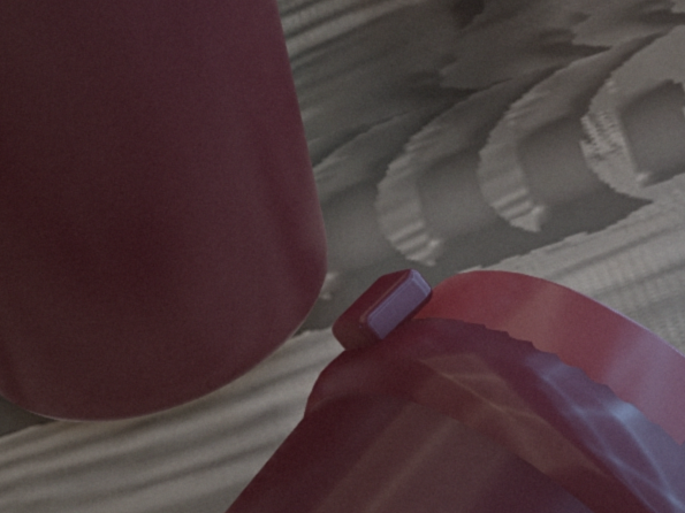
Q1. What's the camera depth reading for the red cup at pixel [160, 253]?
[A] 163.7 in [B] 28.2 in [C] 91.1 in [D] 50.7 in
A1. [B] 28.2 in

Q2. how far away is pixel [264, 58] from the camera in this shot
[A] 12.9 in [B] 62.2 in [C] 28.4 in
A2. [C] 28.4 in

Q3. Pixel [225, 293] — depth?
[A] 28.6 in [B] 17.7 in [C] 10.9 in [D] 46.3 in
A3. [A] 28.6 in

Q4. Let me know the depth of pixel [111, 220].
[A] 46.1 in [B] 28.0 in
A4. [B] 28.0 in

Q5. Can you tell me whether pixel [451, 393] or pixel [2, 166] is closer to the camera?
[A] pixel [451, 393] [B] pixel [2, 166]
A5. [A] pixel [451, 393]

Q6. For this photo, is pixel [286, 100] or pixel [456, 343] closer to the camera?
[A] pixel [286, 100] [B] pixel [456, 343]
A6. [B] pixel [456, 343]

